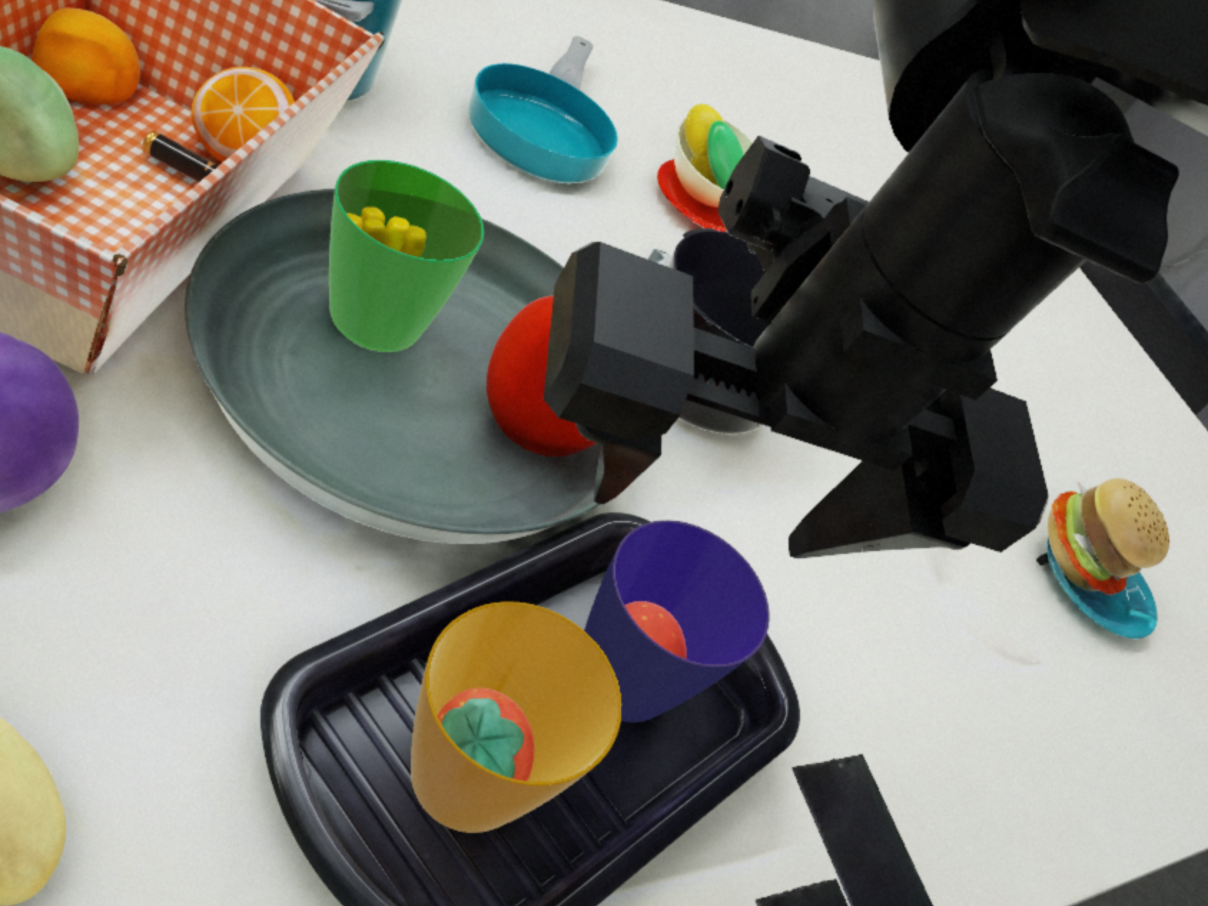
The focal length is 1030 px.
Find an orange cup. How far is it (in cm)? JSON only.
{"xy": [564, 702], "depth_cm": 43.9}
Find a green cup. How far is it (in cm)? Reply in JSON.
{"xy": [369, 288], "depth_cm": 53.1}
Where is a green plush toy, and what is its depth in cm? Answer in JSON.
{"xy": [13, 123], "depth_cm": 50.6}
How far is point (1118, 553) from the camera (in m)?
0.707
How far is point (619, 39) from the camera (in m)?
0.963
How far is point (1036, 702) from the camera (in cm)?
65.3
